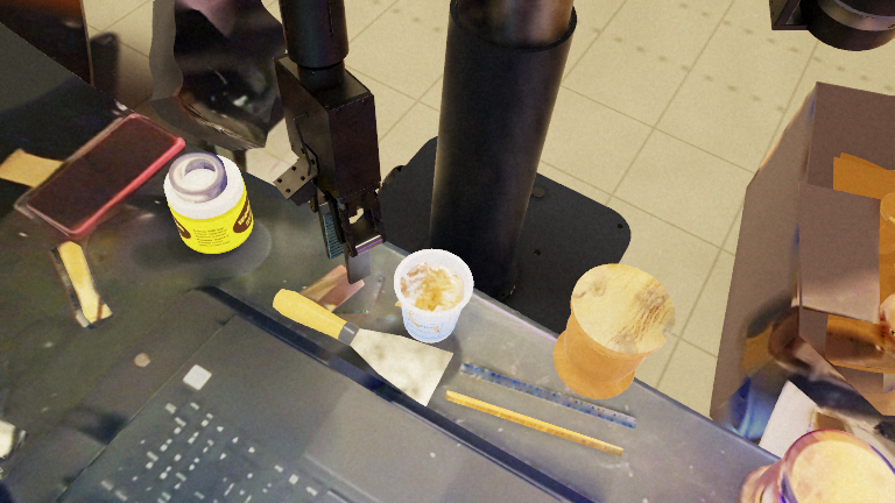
- How wide must the gripper open to fit around the plastic cup near [424, 273]? Measure in centimetres. Leave out the unit.
= 6.8
- Tell me the distance from the viewpoint to the wooden cylinder near [593, 345]. Measure in centimetres. Leave out the unit.
= 60.5
- Need to know how long the phone is before moving on. Measure in centimetres. Leave out the unit.
= 16.9
- Whats the length of the wooden cylinder near [593, 345]
Measure in centimetres. Leave out the unit.
= 13.6
- Estimate the camera's range to the metal scraper. Measure in centimetres. Leave out the unit.
= 67.8
